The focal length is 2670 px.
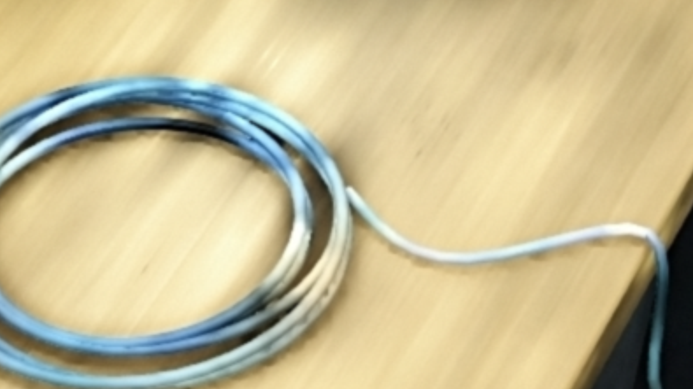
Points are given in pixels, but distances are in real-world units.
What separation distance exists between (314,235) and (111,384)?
0.109 metres

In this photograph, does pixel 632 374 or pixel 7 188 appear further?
pixel 632 374

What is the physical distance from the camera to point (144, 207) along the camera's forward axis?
3.319ft

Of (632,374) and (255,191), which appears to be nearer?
(255,191)

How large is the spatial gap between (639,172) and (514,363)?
109 mm

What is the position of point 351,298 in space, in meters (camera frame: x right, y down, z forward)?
(0.002, 0.039, 0.989)

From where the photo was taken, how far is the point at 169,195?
101.7cm

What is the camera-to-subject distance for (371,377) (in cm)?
96.5

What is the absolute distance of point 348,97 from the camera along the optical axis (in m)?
1.056

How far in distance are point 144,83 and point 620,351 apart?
1.660 feet

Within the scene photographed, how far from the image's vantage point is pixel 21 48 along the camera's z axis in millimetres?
1063

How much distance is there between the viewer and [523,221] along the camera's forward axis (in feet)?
3.342

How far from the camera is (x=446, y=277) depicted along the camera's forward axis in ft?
3.275

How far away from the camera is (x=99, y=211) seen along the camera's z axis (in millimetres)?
1009

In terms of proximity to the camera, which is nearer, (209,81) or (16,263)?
(16,263)

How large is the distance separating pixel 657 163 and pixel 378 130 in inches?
4.31

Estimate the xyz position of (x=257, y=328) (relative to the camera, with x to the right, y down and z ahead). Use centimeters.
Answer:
(-3.3, 4.9, 97.7)
